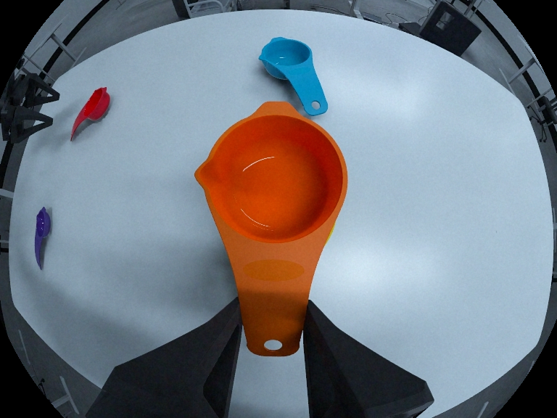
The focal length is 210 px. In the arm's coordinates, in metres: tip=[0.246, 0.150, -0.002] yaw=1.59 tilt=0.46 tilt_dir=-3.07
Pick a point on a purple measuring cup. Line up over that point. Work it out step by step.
Purple measuring cup: at (46, 220)
Spot straight below the gripper: (275, 289)
Gap right in the image ≈ -0.419 m
Gap up in the image ≈ 0.029 m
Image right, in the arm's axes = (cos(yaw), sin(yaw)) = (cos(1.59), sin(1.59)) = (-0.019, 1.000)
Image up, in the arm's axes = (-sin(yaw), cos(yaw)) = (-1.000, -0.019)
Move = gap right · image right + gap up · image up = -0.419 · (-0.019, 1.000) + 0.029 · (-1.000, -0.019) = (-0.021, -0.420) m
New position = tip + move = (0.246, 0.150) + (-0.021, -0.420) = (0.225, -0.270) m
Distance to move = √((-0.021)² + (-0.420)²) = 0.421 m
Lined up already (within 0.02 m)? 0.421 ≥ 0.02, so no
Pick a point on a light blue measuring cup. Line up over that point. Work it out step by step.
Light blue measuring cup: at (286, 60)
Spot straight below the gripper: (275, 289)
Gap right in the image ≈ 0.001 m
Gap up in the image ≈ 0.288 m
Image right, in the arm's axes = (cos(yaw), sin(yaw)) = (cos(1.59), sin(1.59)) = (-0.019, 1.000)
Image up, in the arm's axes = (-sin(yaw), cos(yaw)) = (-1.000, -0.019)
Move = gap right · image right + gap up · image up = 0.001 · (-0.019, 1.000) + 0.288 · (-1.000, -0.019) = (-0.288, -0.004) m
New position = tip + move = (0.246, 0.150) + (-0.288, -0.004) = (-0.042, 0.146) m
Distance to move = √((-0.288)² + (-0.004)²) = 0.288 m
Lined up already (within 0.02 m)? 0.288 ≥ 0.02, so no
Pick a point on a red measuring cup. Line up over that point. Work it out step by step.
Red measuring cup: at (101, 99)
Spot straight below the gripper: (275, 289)
Gap right in the image ≈ -0.300 m
Gap up in the image ≈ 0.236 m
Image right, in the arm's axes = (cos(yaw), sin(yaw)) = (cos(1.59), sin(1.59)) = (-0.019, 1.000)
Image up, in the arm's axes = (-sin(yaw), cos(yaw)) = (-1.000, -0.019)
Move = gap right · image right + gap up · image up = -0.300 · (-0.019, 1.000) + 0.236 · (-1.000, -0.019) = (-0.230, -0.304) m
New position = tip + move = (0.246, 0.150) + (-0.230, -0.304) = (0.016, -0.154) m
Distance to move = √((-0.230)² + (-0.304)²) = 0.381 m
Lined up already (within 0.02 m)? 0.381 ≥ 0.02, so no
